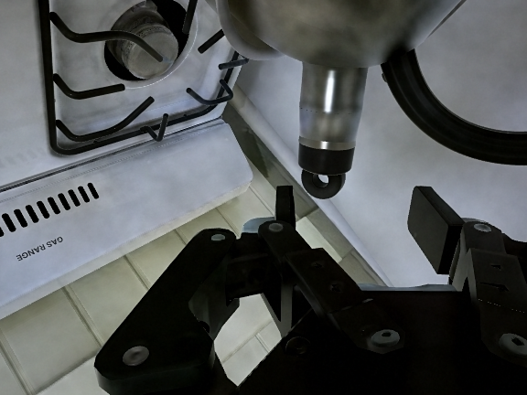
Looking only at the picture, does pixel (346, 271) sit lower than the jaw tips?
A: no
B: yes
B
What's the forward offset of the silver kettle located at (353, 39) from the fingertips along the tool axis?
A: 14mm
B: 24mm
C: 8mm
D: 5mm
B
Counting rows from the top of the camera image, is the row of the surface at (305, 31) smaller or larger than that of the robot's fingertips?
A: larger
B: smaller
B
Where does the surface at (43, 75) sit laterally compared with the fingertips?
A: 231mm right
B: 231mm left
B
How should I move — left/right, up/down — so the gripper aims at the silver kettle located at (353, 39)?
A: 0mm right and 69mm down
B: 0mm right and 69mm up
B
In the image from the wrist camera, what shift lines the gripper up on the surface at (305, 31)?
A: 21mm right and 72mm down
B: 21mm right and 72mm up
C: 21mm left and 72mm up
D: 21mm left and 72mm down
C
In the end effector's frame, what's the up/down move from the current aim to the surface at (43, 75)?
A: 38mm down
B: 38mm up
B
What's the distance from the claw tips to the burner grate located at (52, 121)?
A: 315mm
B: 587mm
A
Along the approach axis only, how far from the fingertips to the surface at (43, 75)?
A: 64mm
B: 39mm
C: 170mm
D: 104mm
C
